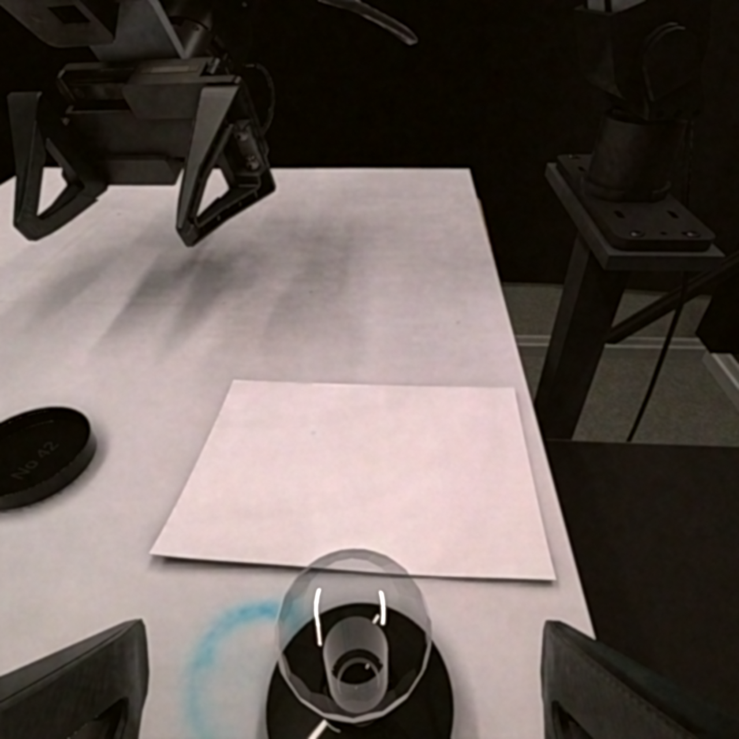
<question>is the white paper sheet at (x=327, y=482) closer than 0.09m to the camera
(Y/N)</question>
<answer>N</answer>
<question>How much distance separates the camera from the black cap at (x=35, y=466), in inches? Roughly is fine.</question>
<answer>9in</answer>
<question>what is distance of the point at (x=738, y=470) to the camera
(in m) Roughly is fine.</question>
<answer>0.44m</answer>
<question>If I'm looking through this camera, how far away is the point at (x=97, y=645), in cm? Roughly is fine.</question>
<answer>7cm</answer>
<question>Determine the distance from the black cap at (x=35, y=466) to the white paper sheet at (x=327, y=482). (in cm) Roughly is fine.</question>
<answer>13cm</answer>
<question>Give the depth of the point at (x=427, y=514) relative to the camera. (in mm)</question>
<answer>197mm</answer>
